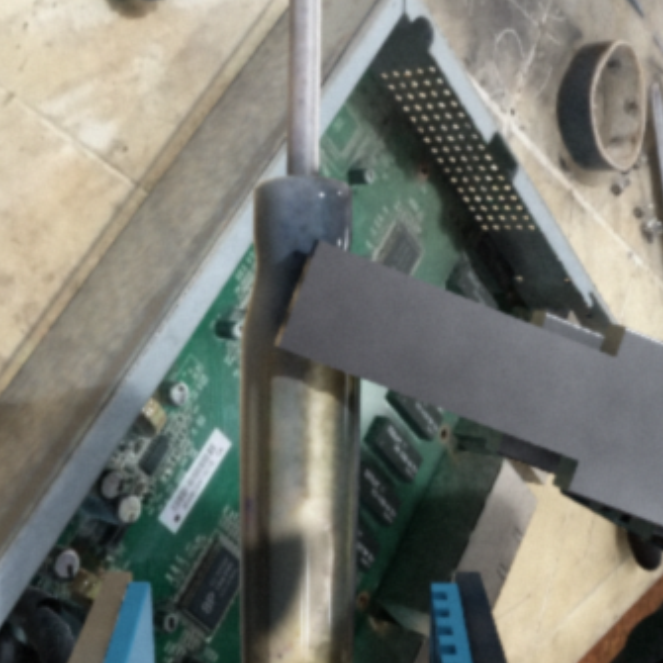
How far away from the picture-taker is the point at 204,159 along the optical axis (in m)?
0.297

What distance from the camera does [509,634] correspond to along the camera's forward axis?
444 mm

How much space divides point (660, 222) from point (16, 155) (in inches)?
13.06

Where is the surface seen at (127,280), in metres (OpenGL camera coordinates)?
(-0.052, 0.013, -0.277)

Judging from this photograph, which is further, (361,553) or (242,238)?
(361,553)

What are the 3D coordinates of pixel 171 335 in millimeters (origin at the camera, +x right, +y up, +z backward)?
(-38, -1, -257)

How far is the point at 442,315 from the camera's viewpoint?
16.3 centimetres

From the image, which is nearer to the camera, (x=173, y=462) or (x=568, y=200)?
(x=173, y=462)

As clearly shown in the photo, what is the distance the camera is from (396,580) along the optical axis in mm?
371

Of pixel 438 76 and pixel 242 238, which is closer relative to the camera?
pixel 242 238

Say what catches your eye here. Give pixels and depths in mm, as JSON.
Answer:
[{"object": "tape roll", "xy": [582, 86], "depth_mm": 441}]

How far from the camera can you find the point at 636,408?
169mm

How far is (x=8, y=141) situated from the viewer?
272mm

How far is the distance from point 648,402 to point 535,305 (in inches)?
10.23

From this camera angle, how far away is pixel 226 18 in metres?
0.321

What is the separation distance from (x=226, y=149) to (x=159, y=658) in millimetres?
141

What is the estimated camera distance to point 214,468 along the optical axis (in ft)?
1.040

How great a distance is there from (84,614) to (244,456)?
0.137m
